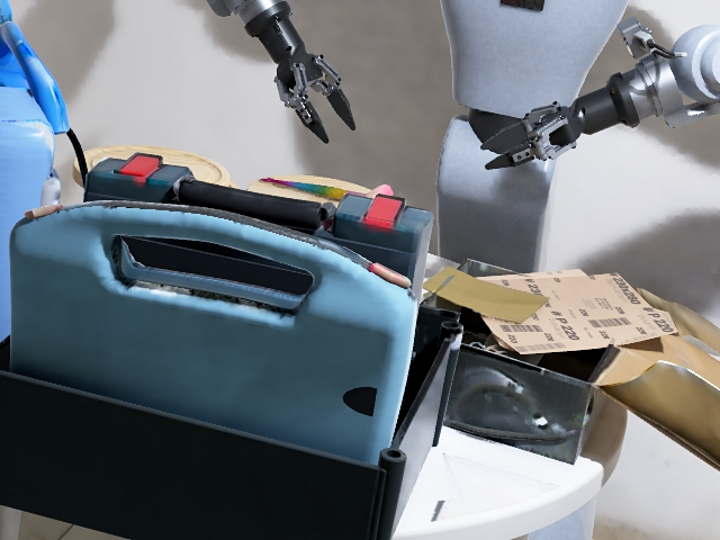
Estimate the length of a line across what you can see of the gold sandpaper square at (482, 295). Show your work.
Physical size ≈ 13.0 cm
Edges: (429, 279), (535, 312)
Apparent size = sqrt((535 - 429)^2 + (312 - 279)^2) = 111 px
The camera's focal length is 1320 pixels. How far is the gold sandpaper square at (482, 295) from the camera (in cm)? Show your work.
Depth = focal length * physical size / apparent size = 1320 * 13.0 / 111 = 154.6 cm
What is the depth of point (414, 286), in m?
1.21
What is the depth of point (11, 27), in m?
1.30
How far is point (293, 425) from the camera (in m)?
1.09
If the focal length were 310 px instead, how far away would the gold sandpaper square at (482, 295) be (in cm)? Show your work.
Depth = focal length * physical size / apparent size = 310 * 13.0 / 111 = 36.3 cm
